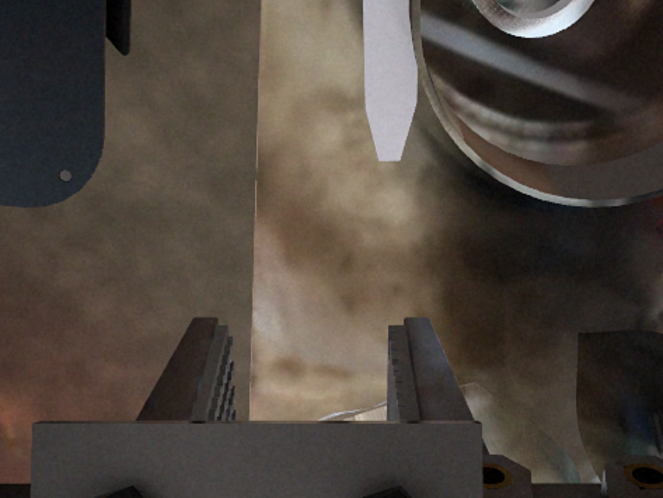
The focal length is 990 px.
Operator: the white tape ring located at column 565, row 6 further from lens than the spot at pixel column 156, row 456
Robot: Yes.
Operator: The spot at pixel column 37, row 14 or the spot at pixel column 391, row 122, which one's closer?
Robot: Pretty sure it's the spot at pixel column 391, row 122.
Operator: Which one is closer to the lens, the spot at pixel column 60, row 135 or the spot at pixel column 509, row 118, in this image?
Robot: That would be the spot at pixel column 509, row 118.
Operator: Using depth, how far is the spot at pixel column 60, row 135 from the white tape ring located at column 565, row 6?
Robot: Just about 688 mm.
Operator: what depth is the spot at pixel column 637, row 142 at
Robot: 367 mm.
